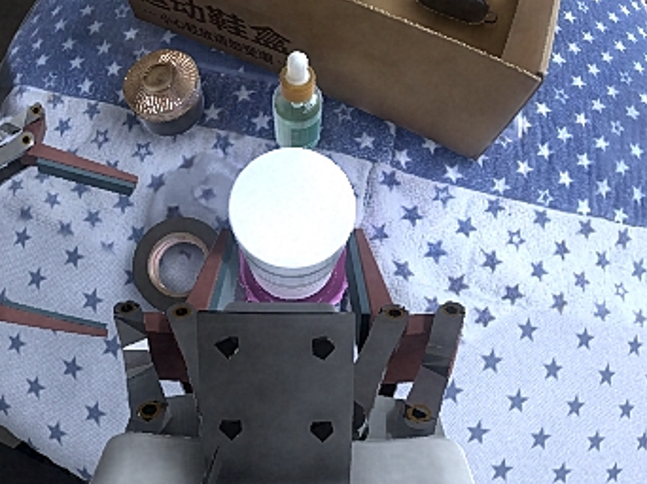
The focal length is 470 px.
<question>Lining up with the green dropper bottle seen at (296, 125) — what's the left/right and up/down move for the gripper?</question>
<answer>0.001 m to the right and 0.034 m up.</answer>
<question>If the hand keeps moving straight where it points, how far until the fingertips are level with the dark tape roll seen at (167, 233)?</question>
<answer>About 0.067 m.</answer>
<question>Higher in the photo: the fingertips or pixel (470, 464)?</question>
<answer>The fingertips.</answer>
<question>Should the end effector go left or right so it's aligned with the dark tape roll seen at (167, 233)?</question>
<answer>Left.</answer>
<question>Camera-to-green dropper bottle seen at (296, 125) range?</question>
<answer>About 0.275 m.</answer>
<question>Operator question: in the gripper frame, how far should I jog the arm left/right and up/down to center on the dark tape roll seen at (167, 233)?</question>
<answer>0.079 m to the left and 0.029 m down.</answer>
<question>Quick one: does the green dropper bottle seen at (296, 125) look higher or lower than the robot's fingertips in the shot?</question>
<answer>Higher.</answer>
